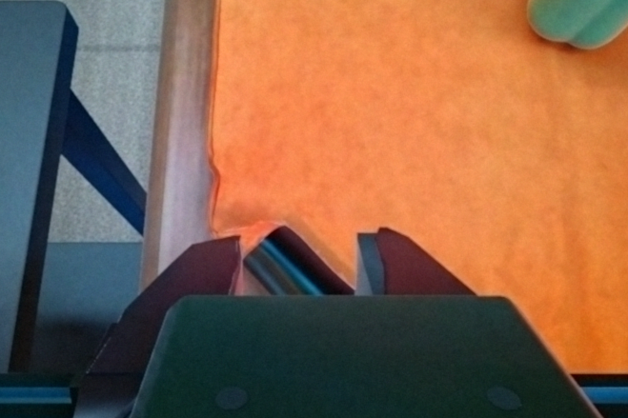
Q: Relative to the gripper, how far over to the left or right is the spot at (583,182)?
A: Right 106 mm
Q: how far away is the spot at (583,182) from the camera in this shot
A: 193 mm
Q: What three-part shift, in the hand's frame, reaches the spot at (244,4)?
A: Left 20 mm / up 54 mm / forward 130 mm
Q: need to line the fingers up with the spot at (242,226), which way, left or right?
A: Left
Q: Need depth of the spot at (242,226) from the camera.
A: 182 mm
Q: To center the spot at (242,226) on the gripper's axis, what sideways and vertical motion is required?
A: Left 18 mm / down 17 mm
